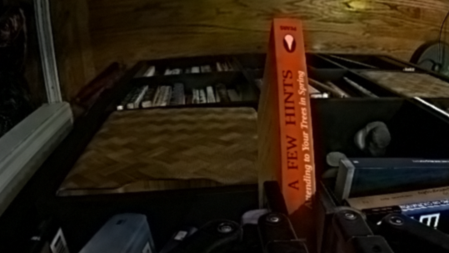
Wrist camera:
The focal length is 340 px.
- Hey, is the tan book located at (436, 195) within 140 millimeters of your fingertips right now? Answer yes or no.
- No
